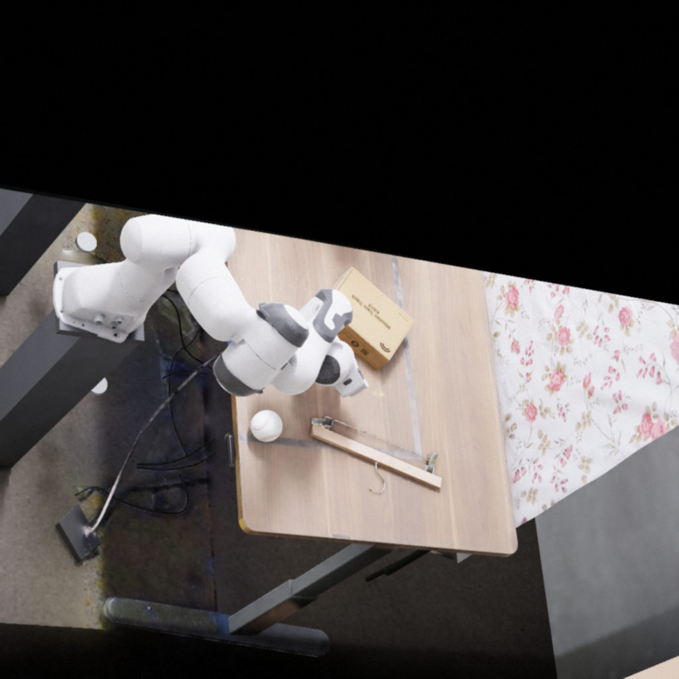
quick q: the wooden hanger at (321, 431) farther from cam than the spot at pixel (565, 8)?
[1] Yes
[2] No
1

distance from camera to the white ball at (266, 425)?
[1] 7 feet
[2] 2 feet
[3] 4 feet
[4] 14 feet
4

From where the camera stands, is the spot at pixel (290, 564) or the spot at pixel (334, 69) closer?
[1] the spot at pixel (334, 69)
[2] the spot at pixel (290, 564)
1

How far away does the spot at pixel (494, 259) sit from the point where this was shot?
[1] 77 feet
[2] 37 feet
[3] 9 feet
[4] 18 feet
3

